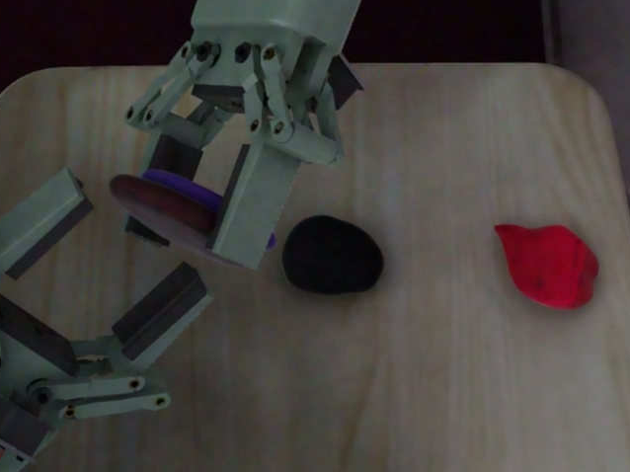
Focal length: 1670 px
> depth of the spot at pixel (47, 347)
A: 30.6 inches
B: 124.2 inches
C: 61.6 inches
A
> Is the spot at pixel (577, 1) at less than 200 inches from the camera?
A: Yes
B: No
A
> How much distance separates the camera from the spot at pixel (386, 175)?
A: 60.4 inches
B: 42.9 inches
B
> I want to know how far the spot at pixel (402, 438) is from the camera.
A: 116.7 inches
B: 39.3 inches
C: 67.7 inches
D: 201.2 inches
B
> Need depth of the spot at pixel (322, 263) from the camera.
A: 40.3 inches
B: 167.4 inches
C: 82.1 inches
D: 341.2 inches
A
